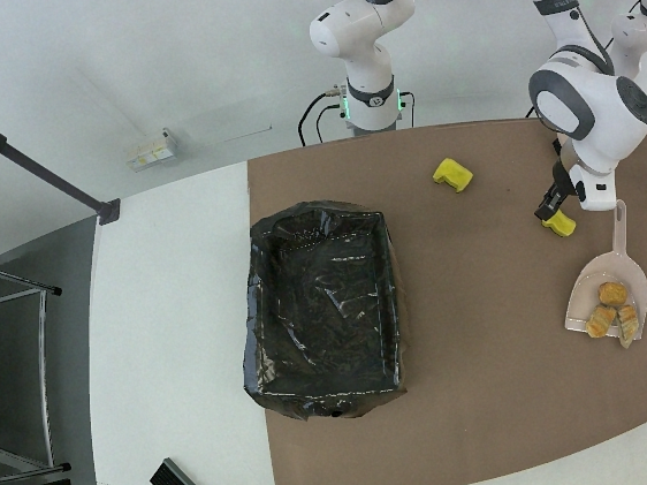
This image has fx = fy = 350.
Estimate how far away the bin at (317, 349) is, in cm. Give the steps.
Physical span ≈ 39.1 cm
Opposite edges: (323, 416), (334, 200)
Span in the image = √((334 − 323)² + (416 − 200)²) = 216 px
Depth = focal length × physical span ÷ span in the image = 350 × 39.1 ÷ 216 = 63.4 cm
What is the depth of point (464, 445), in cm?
58.5
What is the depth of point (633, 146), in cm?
30.6
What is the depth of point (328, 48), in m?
0.57
